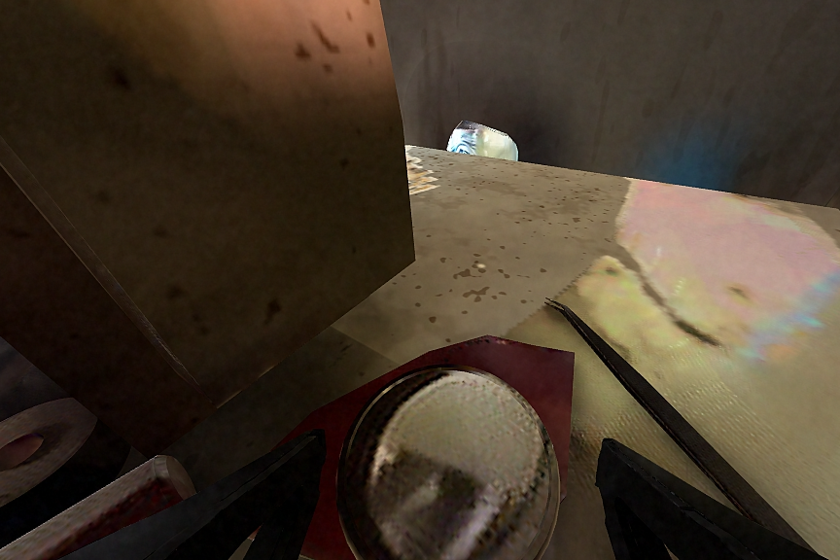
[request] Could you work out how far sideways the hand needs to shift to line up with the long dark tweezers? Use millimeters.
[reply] Right: 86 mm
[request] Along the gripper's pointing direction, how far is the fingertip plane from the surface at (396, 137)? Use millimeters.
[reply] Around 41 mm
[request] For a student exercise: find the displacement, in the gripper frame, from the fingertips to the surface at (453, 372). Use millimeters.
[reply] Left: 2 mm; up: 13 mm; forward: 21 mm
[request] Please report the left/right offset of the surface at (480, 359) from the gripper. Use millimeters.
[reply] Right: 11 mm
